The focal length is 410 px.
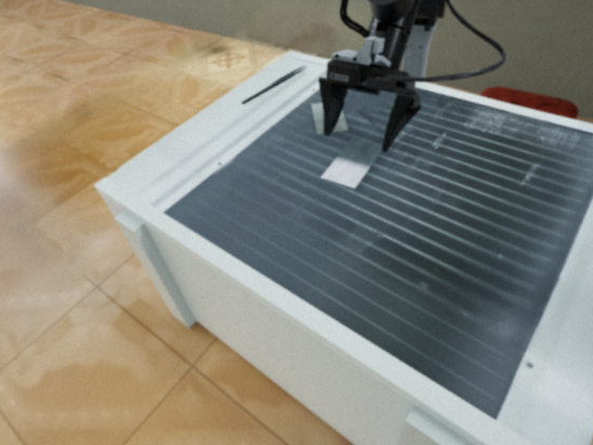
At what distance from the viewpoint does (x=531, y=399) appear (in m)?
0.366

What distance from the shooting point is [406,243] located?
0.496m

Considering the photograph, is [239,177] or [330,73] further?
[239,177]

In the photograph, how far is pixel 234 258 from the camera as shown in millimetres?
500

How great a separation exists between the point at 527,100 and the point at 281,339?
34.90 inches

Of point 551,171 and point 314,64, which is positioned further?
point 314,64

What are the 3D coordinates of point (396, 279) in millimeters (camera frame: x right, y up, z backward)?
(112, -64, -463)

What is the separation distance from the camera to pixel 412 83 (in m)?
0.563

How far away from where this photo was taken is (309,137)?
66.2 centimetres

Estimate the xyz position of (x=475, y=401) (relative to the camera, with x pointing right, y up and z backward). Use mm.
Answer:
(158, -160, -369)

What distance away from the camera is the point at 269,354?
1.972ft

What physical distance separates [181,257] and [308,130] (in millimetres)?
292

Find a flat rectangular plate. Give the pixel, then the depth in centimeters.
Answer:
(340,167), 59.8 centimeters

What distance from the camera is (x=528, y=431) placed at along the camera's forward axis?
349 millimetres

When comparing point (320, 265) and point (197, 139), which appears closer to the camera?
point (320, 265)

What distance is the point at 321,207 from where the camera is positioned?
21.67 inches

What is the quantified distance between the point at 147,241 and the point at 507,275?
0.477 meters

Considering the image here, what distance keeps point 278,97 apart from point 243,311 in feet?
1.343
